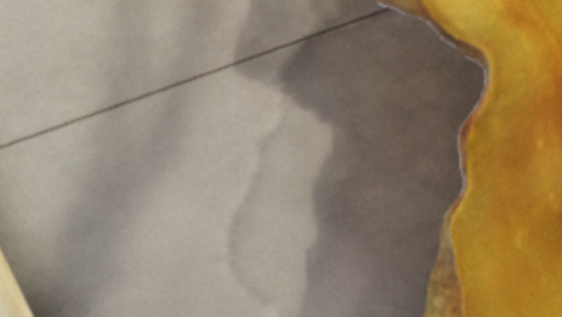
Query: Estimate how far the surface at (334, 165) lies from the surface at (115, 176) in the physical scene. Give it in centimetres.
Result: 4.7
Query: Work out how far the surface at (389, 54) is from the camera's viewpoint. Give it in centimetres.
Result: 27.5
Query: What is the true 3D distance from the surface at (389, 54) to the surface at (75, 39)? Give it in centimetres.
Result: 6.6
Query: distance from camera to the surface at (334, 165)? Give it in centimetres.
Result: 28.0
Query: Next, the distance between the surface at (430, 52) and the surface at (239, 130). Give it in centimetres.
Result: 4.4
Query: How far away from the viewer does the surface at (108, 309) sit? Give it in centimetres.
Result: 27.9
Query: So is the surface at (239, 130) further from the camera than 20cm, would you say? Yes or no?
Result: yes
